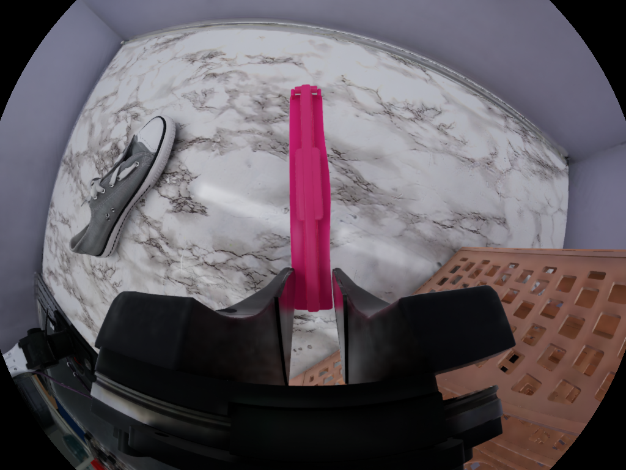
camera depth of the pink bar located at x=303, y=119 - 5.6 in
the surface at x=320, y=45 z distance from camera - 10.7 in
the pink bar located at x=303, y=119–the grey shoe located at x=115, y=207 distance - 11.5 in
